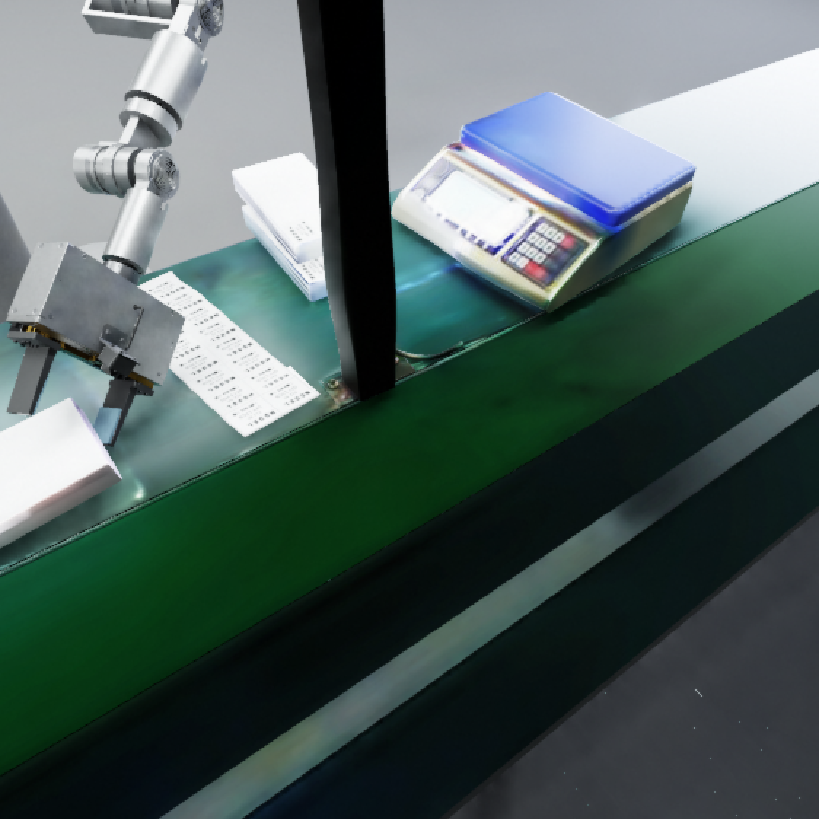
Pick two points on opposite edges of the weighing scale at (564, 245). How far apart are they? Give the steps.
Physical span ≈ 36.3 cm
Opposite edges: (392, 208), (641, 250)
Span in pixels = √((641 − 392)² + (250 − 208)²) = 253 px
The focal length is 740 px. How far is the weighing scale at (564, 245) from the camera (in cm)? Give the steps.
Depth = focal length × physical span / span in pixels = 740 × 36.3 / 253 = 106.2 cm
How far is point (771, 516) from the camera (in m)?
0.818
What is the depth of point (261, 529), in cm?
74.5
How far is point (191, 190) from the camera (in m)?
2.326
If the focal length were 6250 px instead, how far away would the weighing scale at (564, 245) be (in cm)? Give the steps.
Depth = focal length × physical span / span in pixels = 6250 × 36.3 / 253 = 896.7 cm
